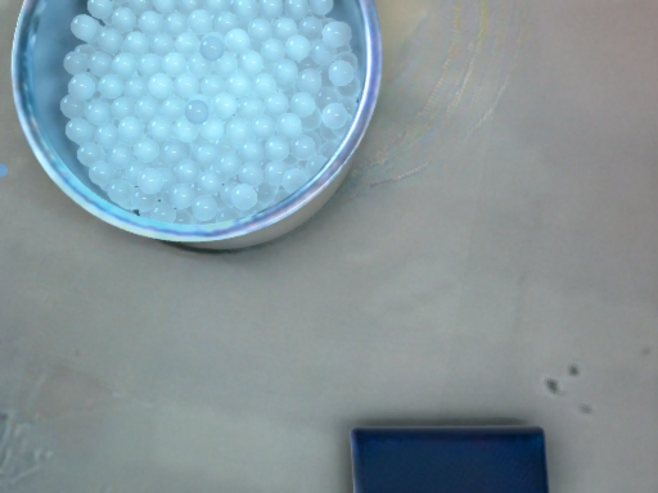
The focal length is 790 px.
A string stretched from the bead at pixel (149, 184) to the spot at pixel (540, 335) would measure 15.8 centimeters.
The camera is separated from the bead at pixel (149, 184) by 27.3 centimeters.
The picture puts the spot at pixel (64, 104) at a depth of 28.6 centimeters.
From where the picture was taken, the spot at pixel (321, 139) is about 29.4 centimeters away.
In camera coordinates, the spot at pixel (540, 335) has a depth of 30.6 centimeters.
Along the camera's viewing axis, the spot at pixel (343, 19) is 29.6 centimeters out.
